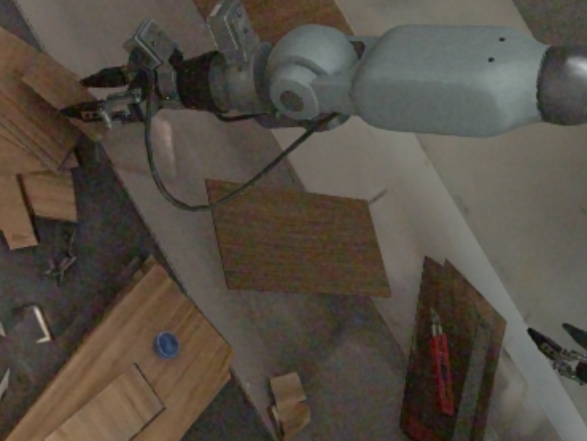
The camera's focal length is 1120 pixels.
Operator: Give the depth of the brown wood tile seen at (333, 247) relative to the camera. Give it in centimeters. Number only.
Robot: 162
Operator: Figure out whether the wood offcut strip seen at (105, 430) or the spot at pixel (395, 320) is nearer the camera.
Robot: wood offcut strip seen at (105, 430)
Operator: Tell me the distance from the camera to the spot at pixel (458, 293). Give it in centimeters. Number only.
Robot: 178
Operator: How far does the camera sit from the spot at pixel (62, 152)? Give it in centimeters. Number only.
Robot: 131
